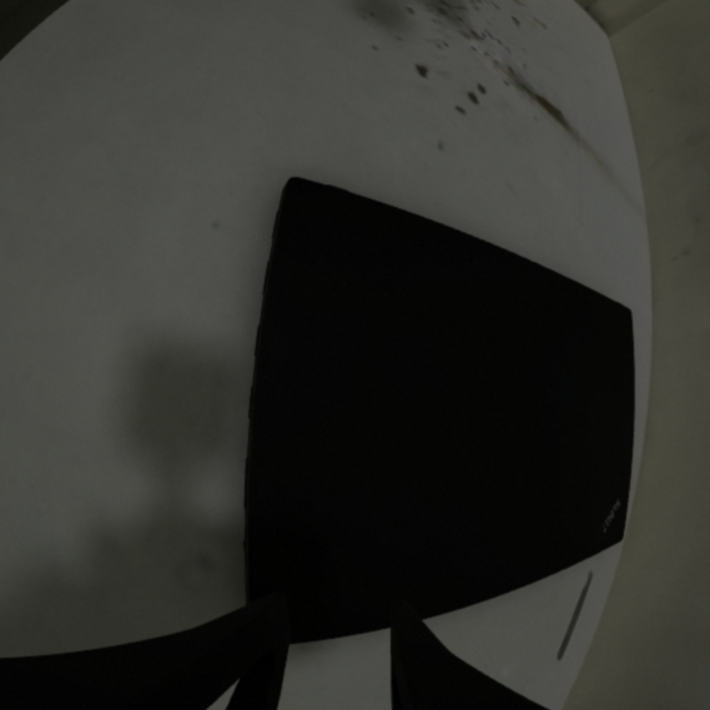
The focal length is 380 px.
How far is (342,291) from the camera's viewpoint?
0.539ft

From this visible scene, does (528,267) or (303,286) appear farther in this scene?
(528,267)

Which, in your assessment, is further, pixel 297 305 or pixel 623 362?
pixel 623 362

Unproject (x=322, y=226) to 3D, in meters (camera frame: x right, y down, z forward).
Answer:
(-0.015, -0.057, 0.163)

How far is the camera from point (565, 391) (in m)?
0.224

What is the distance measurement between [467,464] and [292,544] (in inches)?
3.74

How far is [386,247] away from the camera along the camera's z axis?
0.176 metres

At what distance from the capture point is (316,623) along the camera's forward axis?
142mm

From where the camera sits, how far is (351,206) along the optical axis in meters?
0.170

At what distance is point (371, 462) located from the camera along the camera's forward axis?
16.2cm

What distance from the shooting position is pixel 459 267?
19.4 centimetres

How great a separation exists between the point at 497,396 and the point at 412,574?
0.104 metres

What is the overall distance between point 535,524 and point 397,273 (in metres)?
0.172

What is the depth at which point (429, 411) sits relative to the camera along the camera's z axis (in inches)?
6.97

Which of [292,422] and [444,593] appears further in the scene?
[444,593]

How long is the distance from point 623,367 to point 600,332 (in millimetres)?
46

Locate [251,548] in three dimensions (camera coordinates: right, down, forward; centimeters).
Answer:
(-4.3, 7.7, 13.6)
